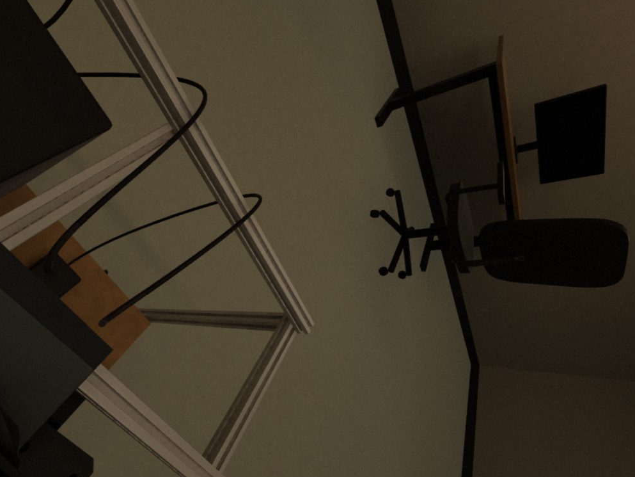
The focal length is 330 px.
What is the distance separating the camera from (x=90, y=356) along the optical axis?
19.4 cm

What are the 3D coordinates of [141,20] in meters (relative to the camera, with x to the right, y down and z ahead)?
(-0.154, -0.182, 0.277)

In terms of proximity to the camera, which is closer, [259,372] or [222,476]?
[222,476]

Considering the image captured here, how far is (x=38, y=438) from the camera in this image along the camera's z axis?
17.4 centimetres

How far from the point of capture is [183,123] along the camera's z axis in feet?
1.000

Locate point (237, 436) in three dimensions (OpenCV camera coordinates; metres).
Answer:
(-0.092, 0.214, 0.336)

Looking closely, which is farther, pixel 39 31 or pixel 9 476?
pixel 39 31

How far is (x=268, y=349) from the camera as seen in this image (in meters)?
0.415

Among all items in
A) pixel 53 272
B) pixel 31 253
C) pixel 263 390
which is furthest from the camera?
pixel 31 253

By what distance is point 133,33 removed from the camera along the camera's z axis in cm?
26.9

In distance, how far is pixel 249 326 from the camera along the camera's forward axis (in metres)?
0.488

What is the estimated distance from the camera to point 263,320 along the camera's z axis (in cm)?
46.7

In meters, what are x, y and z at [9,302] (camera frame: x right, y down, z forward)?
(-0.171, 0.035, 0.160)

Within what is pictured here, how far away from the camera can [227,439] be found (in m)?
0.323

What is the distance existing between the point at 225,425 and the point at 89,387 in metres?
0.179

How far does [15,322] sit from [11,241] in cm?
6.3

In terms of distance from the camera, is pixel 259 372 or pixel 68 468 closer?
pixel 68 468

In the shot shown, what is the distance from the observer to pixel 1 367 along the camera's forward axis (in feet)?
0.505

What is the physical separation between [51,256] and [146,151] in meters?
0.153

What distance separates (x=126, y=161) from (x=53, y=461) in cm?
22.6

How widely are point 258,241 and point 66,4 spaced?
288 millimetres

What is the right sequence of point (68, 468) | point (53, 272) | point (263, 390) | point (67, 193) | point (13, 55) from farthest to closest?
point (263, 390), point (13, 55), point (67, 193), point (68, 468), point (53, 272)

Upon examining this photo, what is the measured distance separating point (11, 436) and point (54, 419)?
9.4 cm
